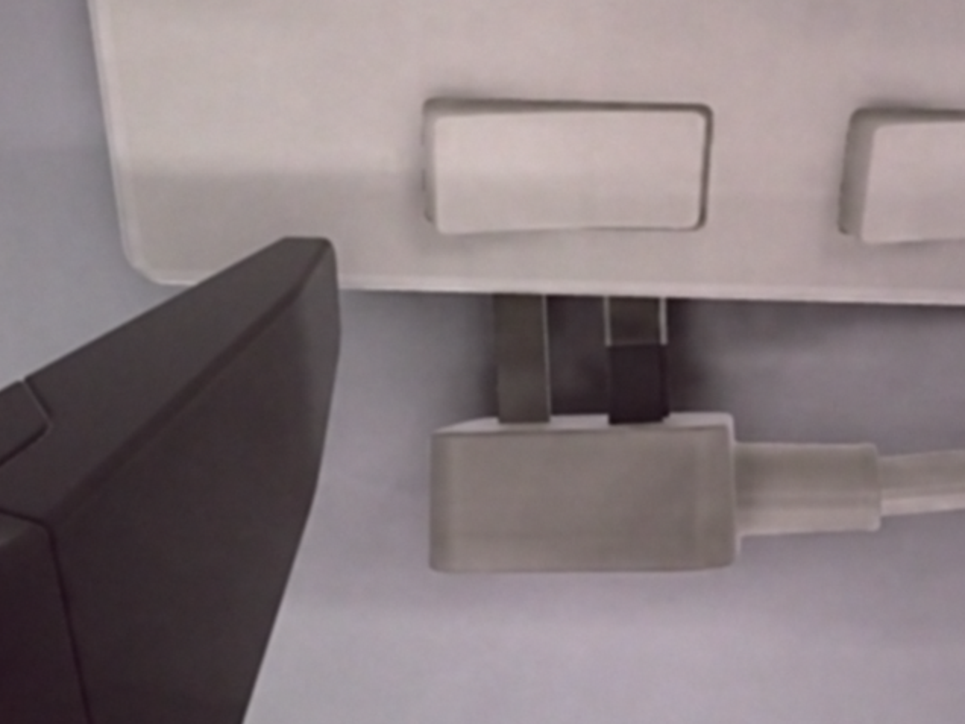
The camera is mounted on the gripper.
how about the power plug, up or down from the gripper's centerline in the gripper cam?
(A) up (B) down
B

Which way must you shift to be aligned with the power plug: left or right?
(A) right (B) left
B

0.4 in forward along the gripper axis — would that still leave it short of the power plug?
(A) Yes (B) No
A

